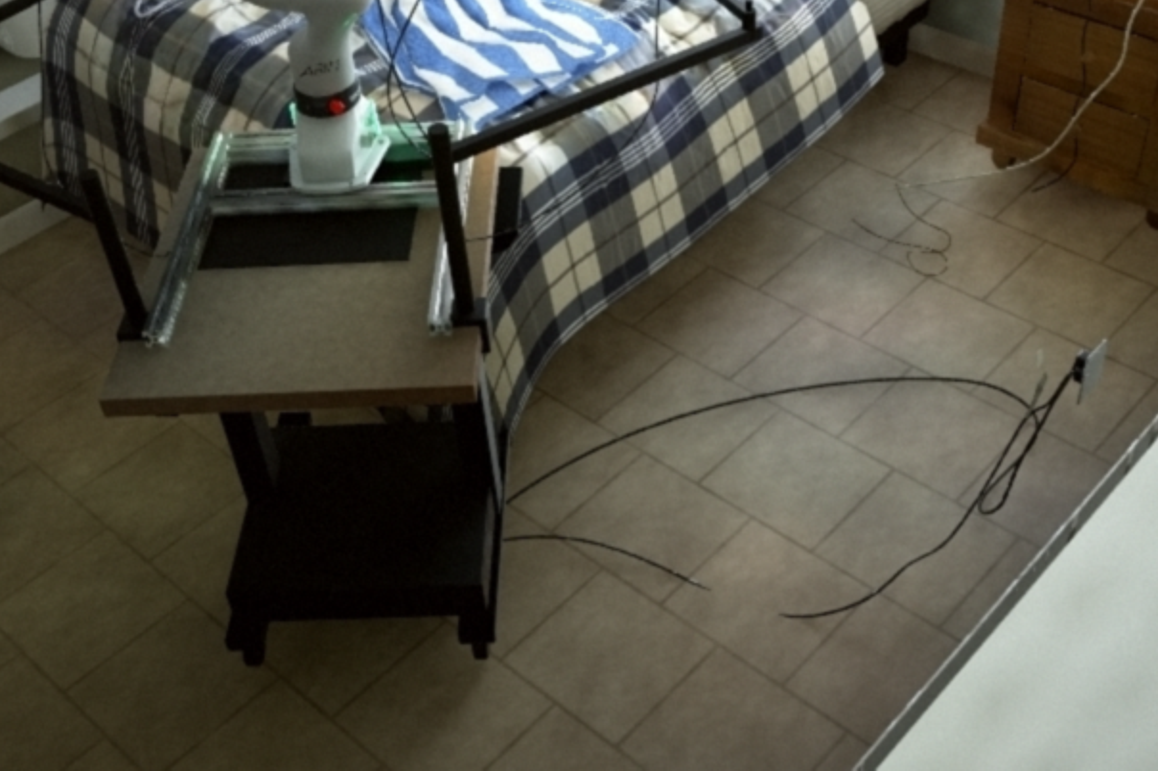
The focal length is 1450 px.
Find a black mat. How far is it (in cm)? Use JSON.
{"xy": [246, 248], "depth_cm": 253.6}
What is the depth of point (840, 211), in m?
3.768
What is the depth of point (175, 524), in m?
3.092
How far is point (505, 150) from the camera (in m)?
2.887
